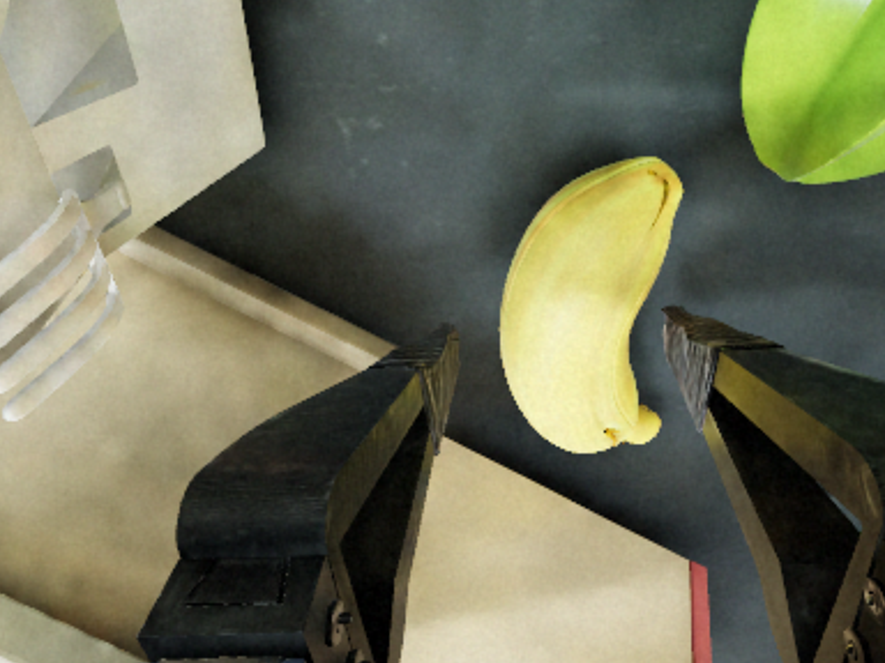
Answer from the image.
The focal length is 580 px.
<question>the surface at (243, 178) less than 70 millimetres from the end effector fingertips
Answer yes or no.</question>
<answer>No.</answer>
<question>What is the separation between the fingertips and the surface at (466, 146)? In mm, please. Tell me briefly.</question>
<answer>52 millimetres from the fingertips.</answer>
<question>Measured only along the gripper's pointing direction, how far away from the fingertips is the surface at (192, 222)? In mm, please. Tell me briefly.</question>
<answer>Estimated 46 millimetres.</answer>
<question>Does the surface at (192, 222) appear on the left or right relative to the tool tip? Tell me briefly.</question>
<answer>Confirmed: left.</answer>
